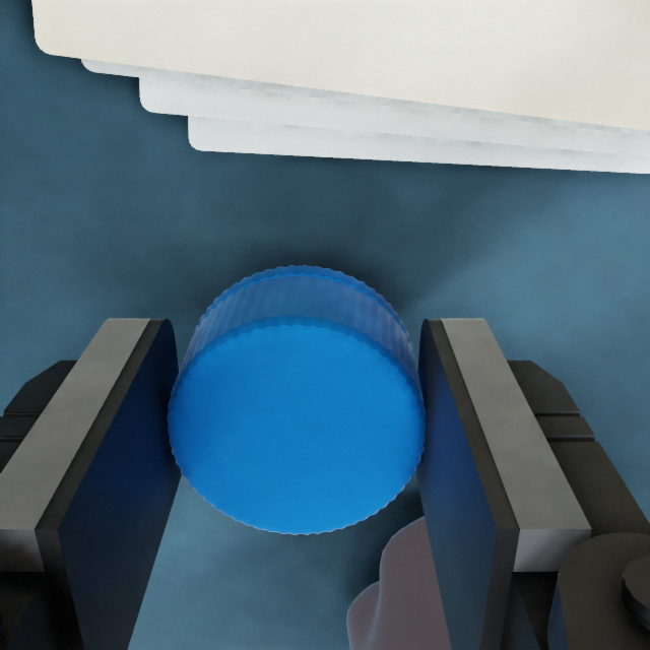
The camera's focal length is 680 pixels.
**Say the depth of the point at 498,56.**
0.081 m

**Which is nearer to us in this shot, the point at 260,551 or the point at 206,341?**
the point at 206,341

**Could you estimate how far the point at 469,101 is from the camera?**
0.084 m

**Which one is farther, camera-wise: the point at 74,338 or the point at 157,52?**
the point at 74,338

